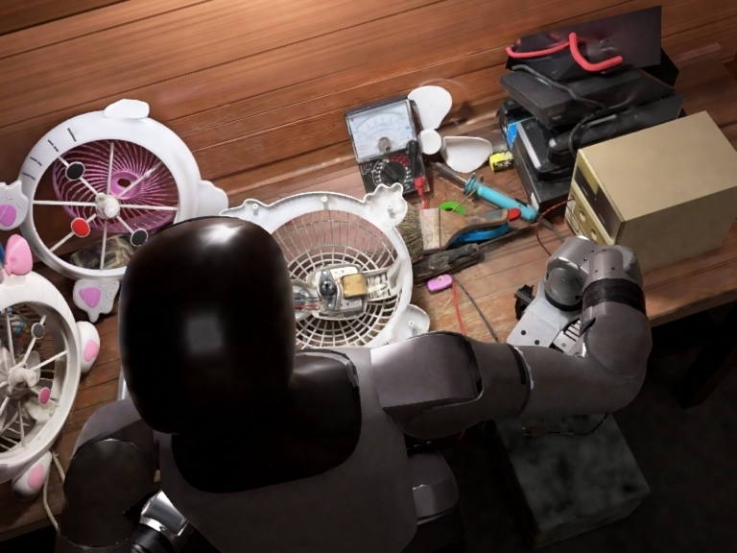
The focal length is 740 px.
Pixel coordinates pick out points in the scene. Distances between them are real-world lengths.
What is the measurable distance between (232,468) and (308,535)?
142 millimetres

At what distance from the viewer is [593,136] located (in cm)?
107.2

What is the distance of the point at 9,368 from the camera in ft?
3.087

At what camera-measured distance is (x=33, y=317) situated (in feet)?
3.729

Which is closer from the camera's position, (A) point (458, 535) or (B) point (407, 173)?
(A) point (458, 535)

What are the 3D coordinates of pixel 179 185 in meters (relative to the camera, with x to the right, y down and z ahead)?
(-0.273, -0.131, 1.071)

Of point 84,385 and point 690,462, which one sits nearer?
point 84,385

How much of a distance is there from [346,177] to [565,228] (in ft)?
1.182

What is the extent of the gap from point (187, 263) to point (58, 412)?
681 millimetres

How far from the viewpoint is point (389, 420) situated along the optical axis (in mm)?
596

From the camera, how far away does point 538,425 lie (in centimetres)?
147.8

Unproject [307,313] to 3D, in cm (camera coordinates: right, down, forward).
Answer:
(-8.7, 5.3, 105.2)

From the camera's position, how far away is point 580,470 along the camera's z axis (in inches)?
56.17

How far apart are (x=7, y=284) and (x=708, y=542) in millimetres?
1420

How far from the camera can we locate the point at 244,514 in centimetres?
61.1

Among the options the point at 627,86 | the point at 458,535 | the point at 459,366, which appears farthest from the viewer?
the point at 627,86

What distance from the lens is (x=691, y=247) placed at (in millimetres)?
1059
